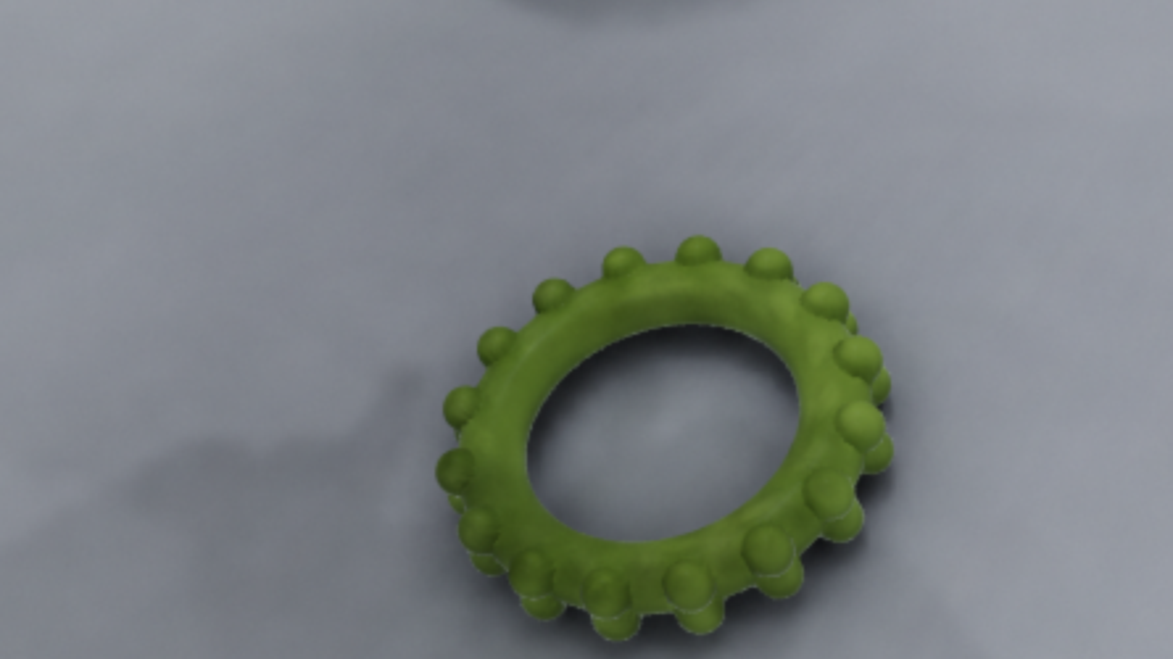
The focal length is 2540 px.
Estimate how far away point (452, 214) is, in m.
0.436
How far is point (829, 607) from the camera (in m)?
0.351
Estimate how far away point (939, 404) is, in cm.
36.9
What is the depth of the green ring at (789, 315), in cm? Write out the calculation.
Actual span ≈ 6.6 cm
Edge pixels: (456, 532), (877, 343)
Apparent span = √((877 - 456)² + (532 - 343)²) = 461 px
Depth = focal length · actual span / apparent span = 2540 · 6.6 / 461 = 36.4 cm
